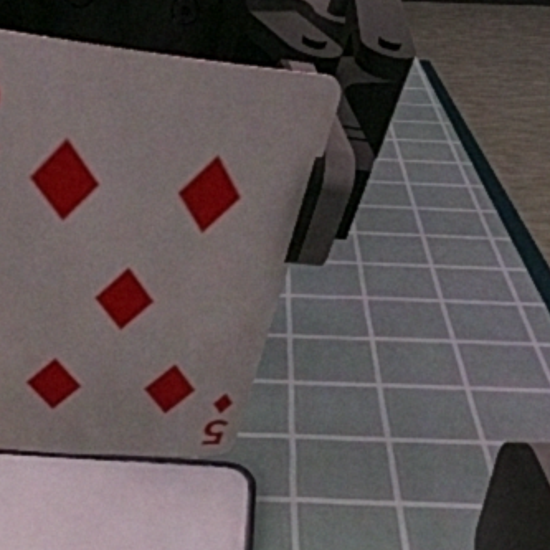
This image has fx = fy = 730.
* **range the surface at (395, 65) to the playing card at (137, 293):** 73 mm
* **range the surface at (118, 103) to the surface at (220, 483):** 243 mm
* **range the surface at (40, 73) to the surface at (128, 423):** 73 mm
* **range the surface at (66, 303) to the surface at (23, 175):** 25 mm
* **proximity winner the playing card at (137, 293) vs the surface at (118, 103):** the surface at (118, 103)
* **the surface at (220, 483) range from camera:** 317 mm
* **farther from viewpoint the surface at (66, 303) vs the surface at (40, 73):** the surface at (66, 303)
